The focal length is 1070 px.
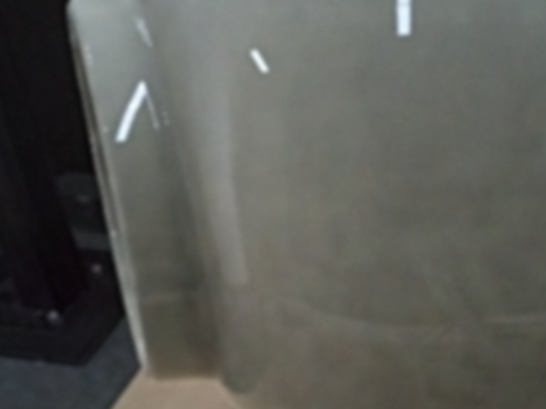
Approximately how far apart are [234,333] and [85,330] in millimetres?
1583

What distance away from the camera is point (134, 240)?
0.14 m

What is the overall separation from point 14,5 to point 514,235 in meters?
1.74

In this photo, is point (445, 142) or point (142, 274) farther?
point (142, 274)

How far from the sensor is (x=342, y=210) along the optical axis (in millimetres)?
118

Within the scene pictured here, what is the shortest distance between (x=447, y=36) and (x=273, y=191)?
26mm

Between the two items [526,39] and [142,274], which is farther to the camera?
[142,274]

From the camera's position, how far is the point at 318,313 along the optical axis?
0.409ft

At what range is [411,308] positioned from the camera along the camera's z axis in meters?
0.12

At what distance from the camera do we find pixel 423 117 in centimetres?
11.4

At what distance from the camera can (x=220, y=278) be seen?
5.21 inches

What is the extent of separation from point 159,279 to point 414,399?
0.116 ft

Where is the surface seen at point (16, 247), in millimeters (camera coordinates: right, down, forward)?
(-388, 67, 1672)

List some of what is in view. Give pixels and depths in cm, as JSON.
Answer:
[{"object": "round ceramic container", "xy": [393, 117], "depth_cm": 11.5}]

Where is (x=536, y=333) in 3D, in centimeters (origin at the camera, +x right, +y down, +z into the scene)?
(3.0, 1.5, 11.9)

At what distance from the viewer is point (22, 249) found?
65.63 inches

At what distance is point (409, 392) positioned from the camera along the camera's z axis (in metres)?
0.13
